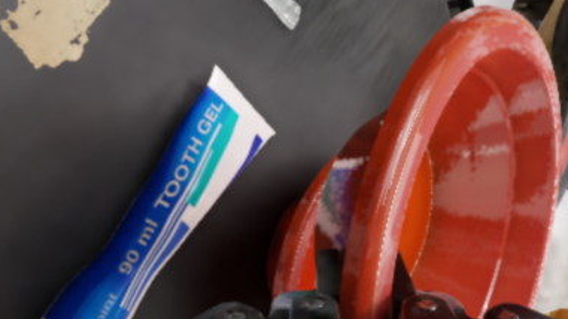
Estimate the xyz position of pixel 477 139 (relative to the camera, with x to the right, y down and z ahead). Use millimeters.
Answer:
(94, -10, 234)

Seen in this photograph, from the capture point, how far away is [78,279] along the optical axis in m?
0.221

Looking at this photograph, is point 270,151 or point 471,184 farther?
point 270,151

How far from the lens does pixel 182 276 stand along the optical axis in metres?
0.286

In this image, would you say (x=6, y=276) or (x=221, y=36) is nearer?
(x=6, y=276)

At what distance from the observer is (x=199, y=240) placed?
0.292 metres

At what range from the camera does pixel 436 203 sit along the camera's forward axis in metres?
0.253

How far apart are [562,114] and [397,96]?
0.644 meters

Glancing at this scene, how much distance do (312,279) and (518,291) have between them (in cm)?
17.3

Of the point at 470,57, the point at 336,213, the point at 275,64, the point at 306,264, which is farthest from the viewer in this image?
the point at 306,264

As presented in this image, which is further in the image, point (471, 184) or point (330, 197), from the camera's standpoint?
point (471, 184)

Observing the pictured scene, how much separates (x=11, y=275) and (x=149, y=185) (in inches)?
2.66

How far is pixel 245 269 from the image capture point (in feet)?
1.065

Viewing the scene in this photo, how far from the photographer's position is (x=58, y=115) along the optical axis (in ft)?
0.737

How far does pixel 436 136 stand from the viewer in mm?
236

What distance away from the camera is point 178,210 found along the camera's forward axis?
236 mm

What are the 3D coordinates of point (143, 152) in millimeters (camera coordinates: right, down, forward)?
(-71, -3, 258)

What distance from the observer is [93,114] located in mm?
236

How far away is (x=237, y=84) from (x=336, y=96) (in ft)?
0.338

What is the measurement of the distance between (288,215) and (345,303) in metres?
0.210

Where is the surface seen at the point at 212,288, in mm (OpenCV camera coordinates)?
(-44, 79, 305)

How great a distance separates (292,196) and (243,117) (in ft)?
0.306

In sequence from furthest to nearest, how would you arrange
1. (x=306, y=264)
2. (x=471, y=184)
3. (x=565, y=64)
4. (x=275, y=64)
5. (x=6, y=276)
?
(x=565, y=64), (x=306, y=264), (x=275, y=64), (x=471, y=184), (x=6, y=276)
